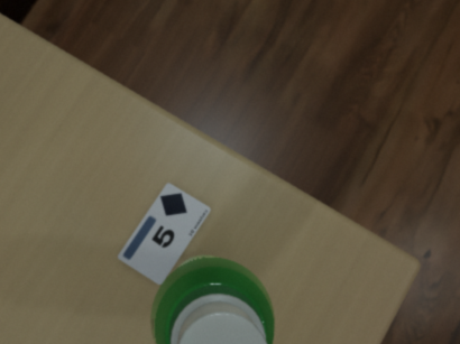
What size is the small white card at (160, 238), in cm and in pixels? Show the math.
Physical span ≈ 8.6 cm
Edges: (138, 272), (189, 195)
Apparent span = √((189 − 138)² + (272 − 195)²) = 92 px
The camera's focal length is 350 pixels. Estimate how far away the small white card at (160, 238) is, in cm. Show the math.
Depth = focal length × physical span ÷ apparent span = 350 × 8.6 ÷ 92 = 32.7 cm
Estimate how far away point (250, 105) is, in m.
0.81
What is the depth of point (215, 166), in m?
0.34
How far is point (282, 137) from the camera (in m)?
0.80
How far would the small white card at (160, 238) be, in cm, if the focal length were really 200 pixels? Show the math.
Depth = focal length × physical span ÷ apparent span = 200 × 8.6 ÷ 92 = 18.7 cm
